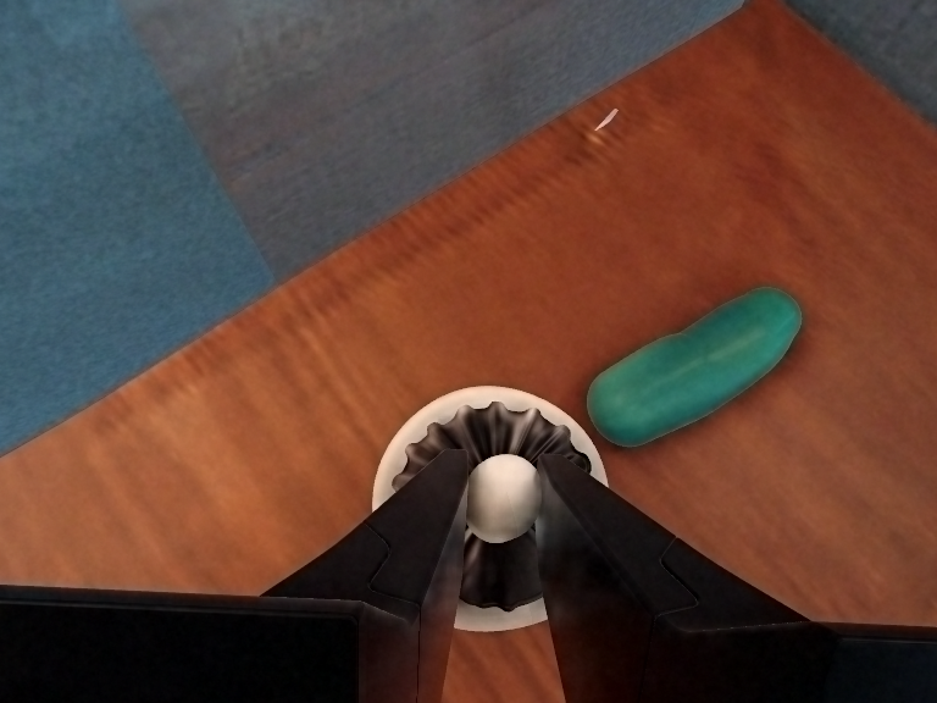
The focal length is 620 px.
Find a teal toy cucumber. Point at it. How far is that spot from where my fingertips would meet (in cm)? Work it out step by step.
Where the fingertips would meet: at (494, 479), depth ~ 11.1 cm
Teal toy cucumber: at (759, 317), depth ~ 17.6 cm
Ahead = object depth - fingertip depth = 17.6 - 11.1 = 6.5 cm
Right of the fingertips ~ 7.8 cm
Down from the fingertips ~ -3.2 cm
Total distance = sqrt(ahead**2 + right**2 + down**2) = sqrt(6.5**2 + 7.8**2 + (-3.2)**2) = 10.6 cm
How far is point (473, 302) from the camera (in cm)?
20.0
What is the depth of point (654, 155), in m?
0.223
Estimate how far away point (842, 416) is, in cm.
19.2
